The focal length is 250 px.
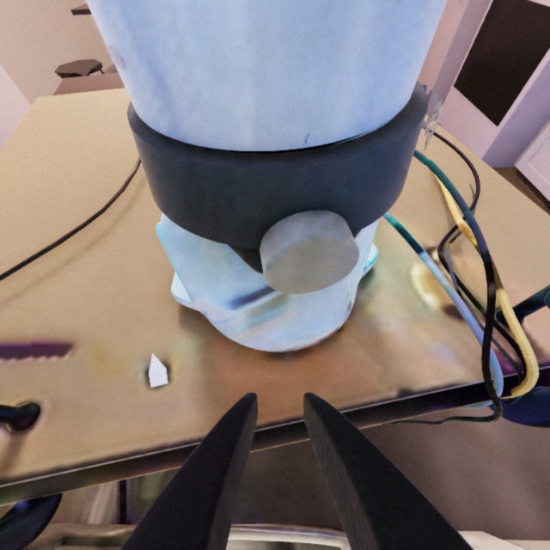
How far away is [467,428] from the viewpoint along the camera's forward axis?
87.8 cm

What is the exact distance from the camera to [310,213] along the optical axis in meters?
0.081

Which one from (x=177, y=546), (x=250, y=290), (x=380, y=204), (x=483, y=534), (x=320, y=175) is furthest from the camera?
(x=483, y=534)

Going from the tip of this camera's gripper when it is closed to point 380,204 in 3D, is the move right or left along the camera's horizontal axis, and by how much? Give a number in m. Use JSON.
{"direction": "right", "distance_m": 0.037}

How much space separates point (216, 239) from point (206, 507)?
0.252 ft

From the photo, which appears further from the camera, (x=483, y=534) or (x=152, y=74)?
(x=483, y=534)

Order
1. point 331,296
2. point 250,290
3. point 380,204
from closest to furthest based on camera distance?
point 380,204, point 250,290, point 331,296

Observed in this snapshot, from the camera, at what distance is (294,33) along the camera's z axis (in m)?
0.050

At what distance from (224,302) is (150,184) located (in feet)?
0.259

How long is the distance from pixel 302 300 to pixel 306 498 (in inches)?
37.56

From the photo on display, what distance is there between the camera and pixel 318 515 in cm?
76.3

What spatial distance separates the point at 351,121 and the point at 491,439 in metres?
1.237

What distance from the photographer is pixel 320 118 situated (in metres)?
0.065

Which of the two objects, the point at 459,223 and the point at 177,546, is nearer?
the point at 177,546

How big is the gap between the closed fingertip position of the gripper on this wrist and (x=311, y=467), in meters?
0.937

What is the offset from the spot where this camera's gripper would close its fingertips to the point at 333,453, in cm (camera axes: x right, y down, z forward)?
(1.5, -0.4, -3.5)

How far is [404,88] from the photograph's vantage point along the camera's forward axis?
7.3 centimetres

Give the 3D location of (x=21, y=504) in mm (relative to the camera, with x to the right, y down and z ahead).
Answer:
(-168, 152, 164)

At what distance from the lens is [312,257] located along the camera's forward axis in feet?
0.273

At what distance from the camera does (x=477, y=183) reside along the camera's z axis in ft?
0.966

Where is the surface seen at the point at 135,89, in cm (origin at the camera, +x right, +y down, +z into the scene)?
(-4.1, -5.4, 7.2)

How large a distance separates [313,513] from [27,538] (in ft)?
2.882

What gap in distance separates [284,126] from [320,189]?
20 mm

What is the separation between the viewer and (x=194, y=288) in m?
0.166

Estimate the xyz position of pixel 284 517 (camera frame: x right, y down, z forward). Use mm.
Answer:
(31, 750, 762)

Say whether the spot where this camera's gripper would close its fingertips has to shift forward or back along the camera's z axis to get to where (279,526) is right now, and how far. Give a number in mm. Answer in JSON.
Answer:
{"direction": "forward", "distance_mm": 44}
